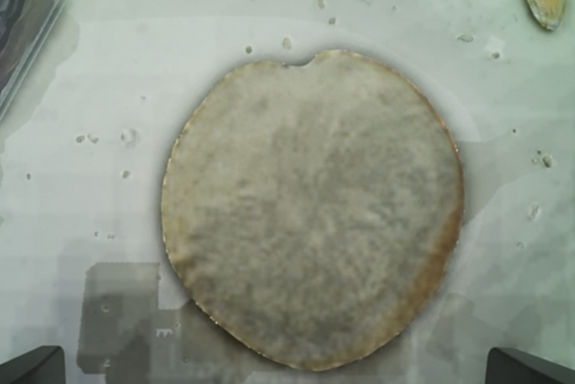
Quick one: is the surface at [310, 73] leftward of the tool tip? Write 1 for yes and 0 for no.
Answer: 0
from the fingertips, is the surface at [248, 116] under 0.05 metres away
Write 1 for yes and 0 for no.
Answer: 0
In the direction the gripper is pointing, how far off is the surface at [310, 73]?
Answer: 2.5 inches
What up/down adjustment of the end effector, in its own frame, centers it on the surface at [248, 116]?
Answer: up 2.0 inches
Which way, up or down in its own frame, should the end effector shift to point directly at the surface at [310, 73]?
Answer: up
